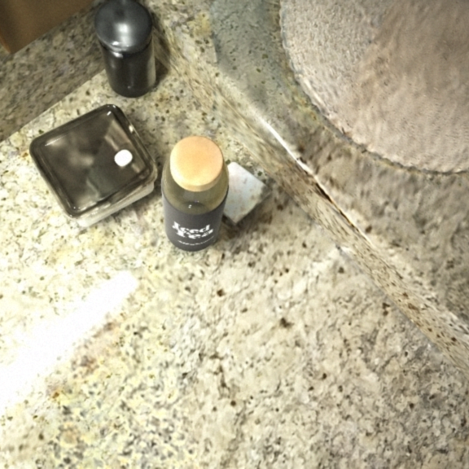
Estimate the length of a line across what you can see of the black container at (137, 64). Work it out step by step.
Physical size ≈ 6.4 cm
Opposite edges: (100, 50), (153, 47)
Size in the image = √((153 − 100)² + (50 − 47)²) = 53 px
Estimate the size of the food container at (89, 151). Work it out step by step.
Physical size ≈ 12.4 cm
Opposite edges: (48, 188), (141, 139)
Size in the image = √((141 − 48)² + (188 − 139)²) = 105 px
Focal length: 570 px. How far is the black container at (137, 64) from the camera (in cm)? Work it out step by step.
Depth = focal length × physical size / size in the image = 570 × 6.4 / 53 = 68.8 cm
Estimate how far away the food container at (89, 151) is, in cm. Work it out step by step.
Depth = focal length × physical size / size in the image = 570 × 12.4 / 105 = 67.3 cm
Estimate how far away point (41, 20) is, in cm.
14.5
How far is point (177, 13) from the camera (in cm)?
69.5
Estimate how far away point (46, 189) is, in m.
0.734
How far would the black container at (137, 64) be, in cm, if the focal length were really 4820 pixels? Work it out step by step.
Depth = focal length × physical size / size in the image = 4820 × 6.4 / 53 = 582.0 cm
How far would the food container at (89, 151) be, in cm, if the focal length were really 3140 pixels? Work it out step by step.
Depth = focal length × physical size / size in the image = 3140 × 12.4 / 105 = 370.8 cm
